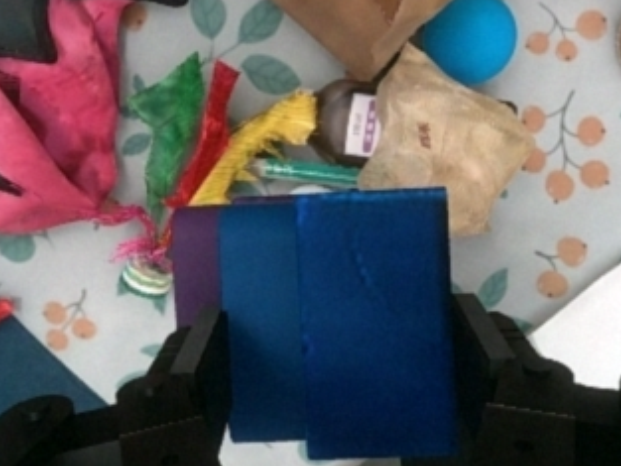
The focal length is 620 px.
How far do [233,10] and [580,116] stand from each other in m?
0.267

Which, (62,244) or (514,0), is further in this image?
(62,244)

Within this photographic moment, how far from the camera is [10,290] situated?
0.507 metres

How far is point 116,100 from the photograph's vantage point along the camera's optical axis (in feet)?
1.537

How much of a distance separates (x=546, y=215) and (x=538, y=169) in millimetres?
35

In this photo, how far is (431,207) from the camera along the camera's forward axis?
5.62 inches

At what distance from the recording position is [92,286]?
50.2 centimetres

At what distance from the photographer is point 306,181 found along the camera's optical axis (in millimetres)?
464

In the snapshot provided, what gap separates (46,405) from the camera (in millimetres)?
106

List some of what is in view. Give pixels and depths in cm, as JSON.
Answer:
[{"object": "blue toy block", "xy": [310, 274], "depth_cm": 14.5}, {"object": "colourful feather toy", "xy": [147, 274], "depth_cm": 46.2}]

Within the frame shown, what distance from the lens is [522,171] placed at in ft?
1.519

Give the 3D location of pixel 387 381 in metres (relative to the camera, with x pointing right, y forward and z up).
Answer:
(0.018, 0.146, -0.034)

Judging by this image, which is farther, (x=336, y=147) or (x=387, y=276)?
(x=336, y=147)

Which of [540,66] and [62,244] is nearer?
[540,66]

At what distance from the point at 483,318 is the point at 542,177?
0.360 m

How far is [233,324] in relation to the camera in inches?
5.83

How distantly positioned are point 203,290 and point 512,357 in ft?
0.306

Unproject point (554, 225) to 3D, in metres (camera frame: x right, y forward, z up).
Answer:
(0.184, 0.468, 0.006)
